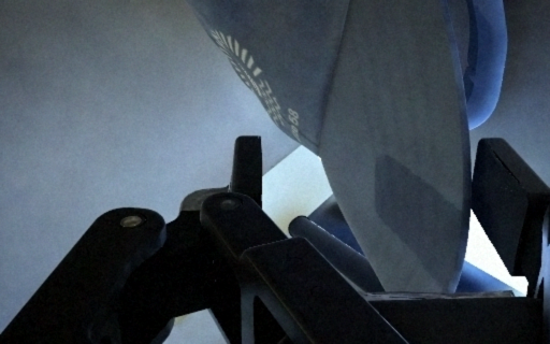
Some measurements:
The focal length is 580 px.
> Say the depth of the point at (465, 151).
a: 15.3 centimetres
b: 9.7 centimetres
a
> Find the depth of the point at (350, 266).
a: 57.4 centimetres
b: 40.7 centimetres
b
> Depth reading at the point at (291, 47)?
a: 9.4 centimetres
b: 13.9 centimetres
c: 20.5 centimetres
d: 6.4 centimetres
c
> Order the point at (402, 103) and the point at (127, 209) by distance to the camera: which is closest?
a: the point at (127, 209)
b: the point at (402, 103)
a
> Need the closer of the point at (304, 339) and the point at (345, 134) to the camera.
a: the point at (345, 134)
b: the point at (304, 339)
b
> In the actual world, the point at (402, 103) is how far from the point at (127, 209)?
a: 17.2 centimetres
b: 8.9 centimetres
b
